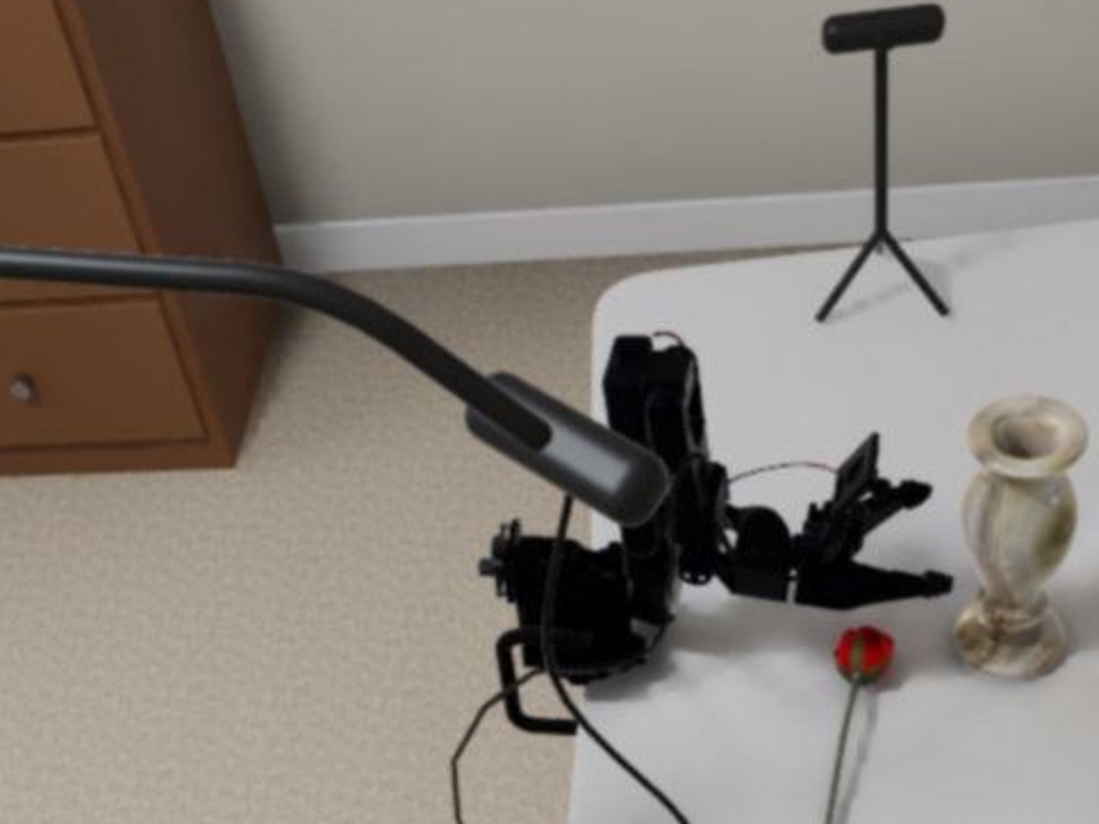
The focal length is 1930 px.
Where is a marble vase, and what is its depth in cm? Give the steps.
Position in the image: (1025, 501)
Endpoints: (962, 532), (1073, 540)
Size in the image = √((1073 - 962)² + (540 - 532)²) = 111 px
Real size ≈ 7.0 cm
Distance = focal length · real size / size in the image = 1930 · 7.0 / 111 = 121.7 cm
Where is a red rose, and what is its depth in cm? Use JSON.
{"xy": [872, 661], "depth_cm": 132.8}
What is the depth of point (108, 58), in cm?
232.5
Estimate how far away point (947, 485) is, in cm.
146.8
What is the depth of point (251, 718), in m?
2.467
